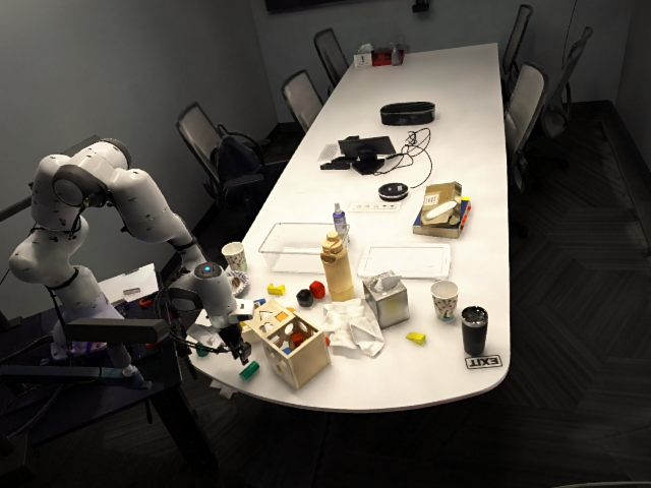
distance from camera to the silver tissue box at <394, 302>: 153 centimetres
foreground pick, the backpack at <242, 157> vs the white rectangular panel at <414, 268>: the white rectangular panel
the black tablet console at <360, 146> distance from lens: 244 centimetres
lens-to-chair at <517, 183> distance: 265 centimetres
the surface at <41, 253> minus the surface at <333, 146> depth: -156 centimetres
